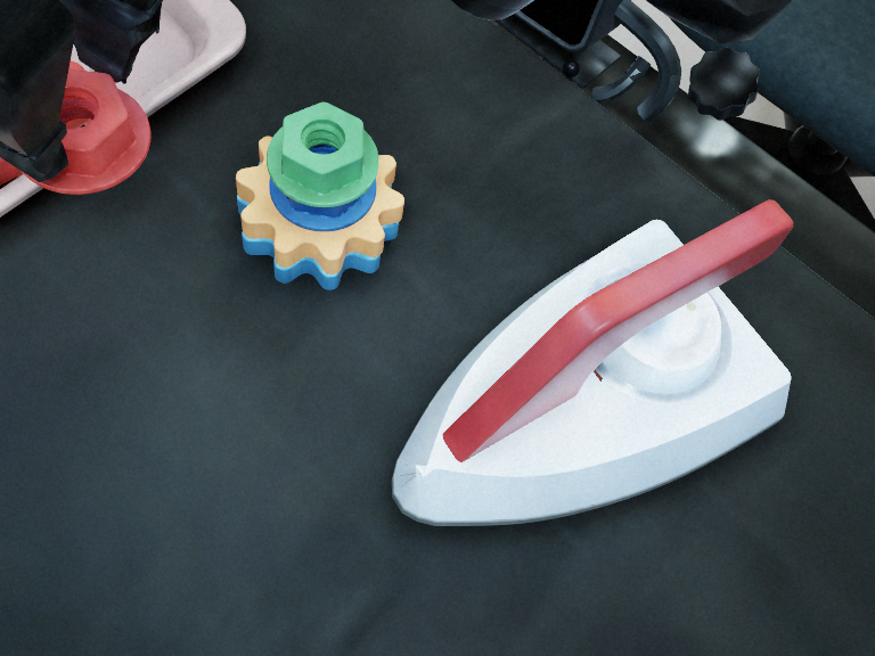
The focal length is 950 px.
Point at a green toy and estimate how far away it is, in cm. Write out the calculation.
Position in the image: (286, 172)
Edge pixels: (275, 134), (372, 182)
Size in pixels = sqrt((372 - 275)**2 + (182 - 134)**2) = 108 px
True size ~ 3.4 cm
Distance = focal length * true size / size in pixels = 950 * 3.4 / 108 = 29.9 cm
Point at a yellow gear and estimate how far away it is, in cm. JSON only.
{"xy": [386, 203], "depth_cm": 30.7}
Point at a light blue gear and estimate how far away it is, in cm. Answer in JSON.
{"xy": [360, 261], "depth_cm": 31.2}
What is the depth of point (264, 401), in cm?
29.2
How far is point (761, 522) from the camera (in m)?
0.294
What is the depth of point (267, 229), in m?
0.302
